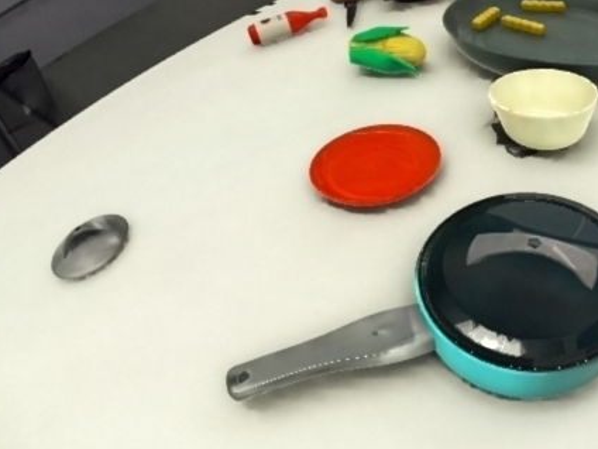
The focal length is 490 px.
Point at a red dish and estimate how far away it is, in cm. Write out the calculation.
Location: (385, 170)
Edge pixels: (310, 178), (441, 151)
Apparent size = √((441 − 310)² + (178 − 151)²) = 134 px
Real size ≈ 9.5 cm
Distance from the camera = focal length × real size / apparent size = 490 × 9.5 / 134 = 34.7 cm
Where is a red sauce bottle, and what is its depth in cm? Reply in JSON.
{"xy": [274, 31], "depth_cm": 60.9}
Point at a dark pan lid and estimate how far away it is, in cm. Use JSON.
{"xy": [549, 305], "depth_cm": 18.7}
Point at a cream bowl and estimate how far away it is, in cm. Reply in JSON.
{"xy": [531, 100], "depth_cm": 33.6}
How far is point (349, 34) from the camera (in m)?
0.572
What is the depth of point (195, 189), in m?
0.404
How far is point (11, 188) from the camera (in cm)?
54.6
